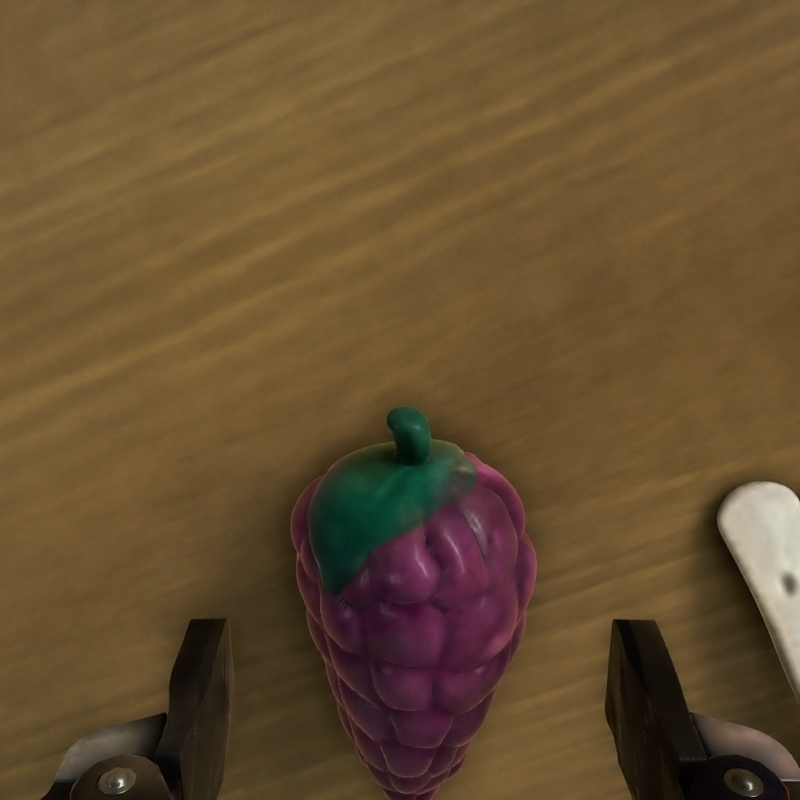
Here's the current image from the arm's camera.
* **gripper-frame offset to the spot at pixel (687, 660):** Right 0.061m; down 0.024m; forward 0.027m.
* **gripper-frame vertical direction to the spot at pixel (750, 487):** Up.
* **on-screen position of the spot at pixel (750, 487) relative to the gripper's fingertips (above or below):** Above.
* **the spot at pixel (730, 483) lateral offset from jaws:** Right 0.067m.
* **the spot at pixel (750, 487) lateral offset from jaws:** Right 0.071m.
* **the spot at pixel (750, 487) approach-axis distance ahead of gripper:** 0.028m.
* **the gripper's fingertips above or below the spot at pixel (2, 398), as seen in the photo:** Below.
